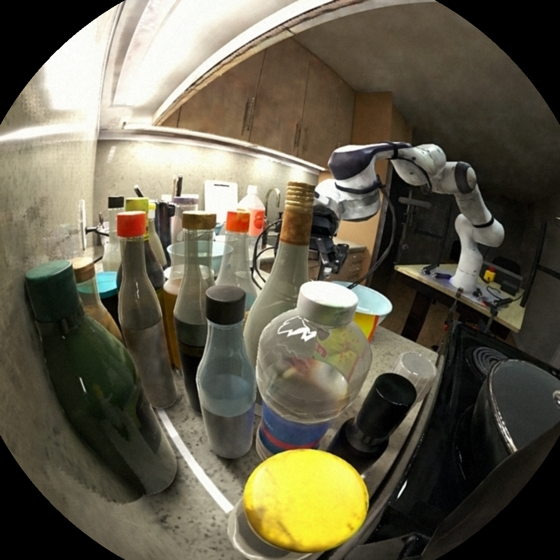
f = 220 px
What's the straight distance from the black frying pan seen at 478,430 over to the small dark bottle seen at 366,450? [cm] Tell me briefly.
roughly 14.2 cm
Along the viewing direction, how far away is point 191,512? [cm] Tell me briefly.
Maybe 11.6 cm.
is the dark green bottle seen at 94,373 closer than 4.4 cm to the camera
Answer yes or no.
no
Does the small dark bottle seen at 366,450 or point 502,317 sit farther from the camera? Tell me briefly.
I'd go with point 502,317.
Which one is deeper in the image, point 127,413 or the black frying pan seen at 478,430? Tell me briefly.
The black frying pan seen at 478,430 is the more distant one.
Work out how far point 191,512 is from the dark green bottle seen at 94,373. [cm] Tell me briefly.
~18.1 cm
